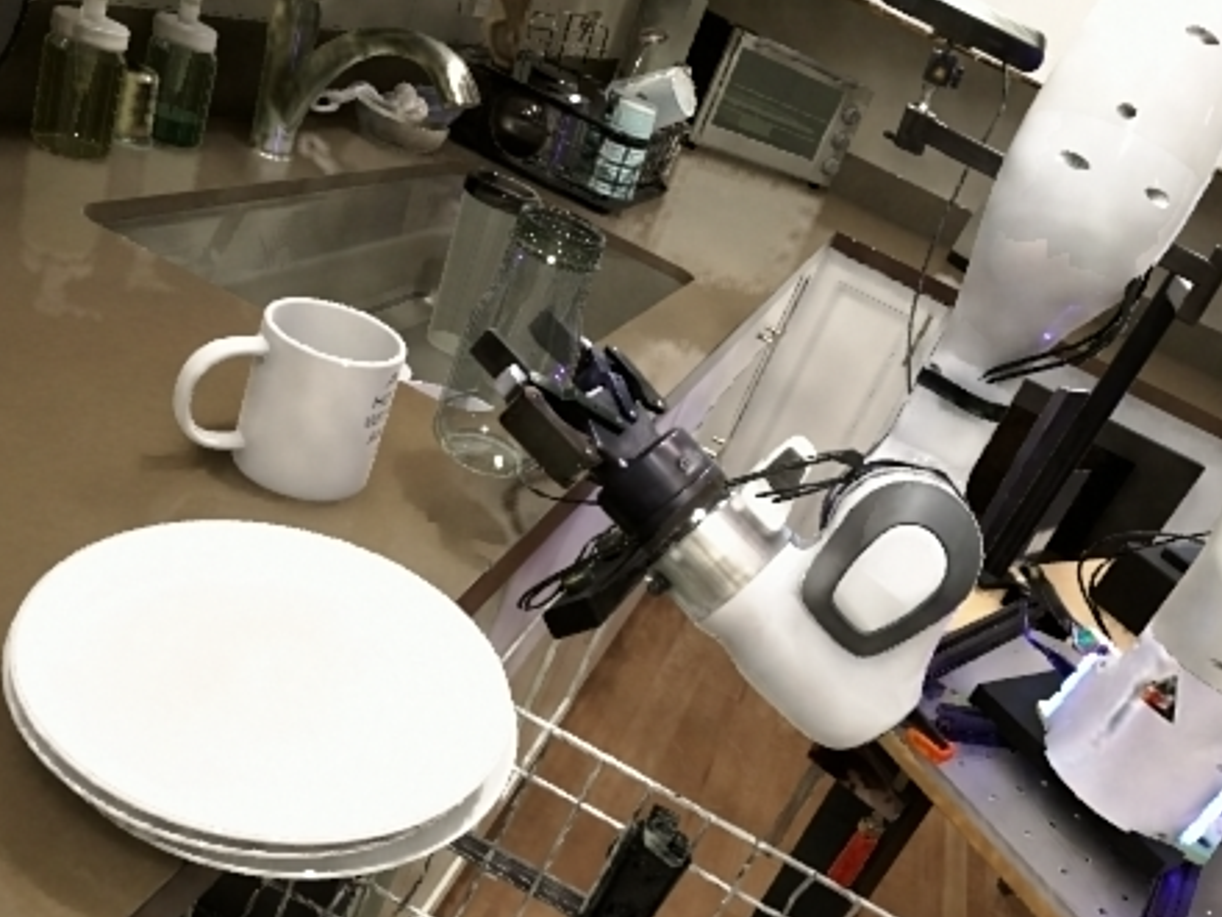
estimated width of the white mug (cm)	11.2
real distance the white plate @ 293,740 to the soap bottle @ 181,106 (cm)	84.8
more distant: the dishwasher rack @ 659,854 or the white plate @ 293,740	dishwasher rack
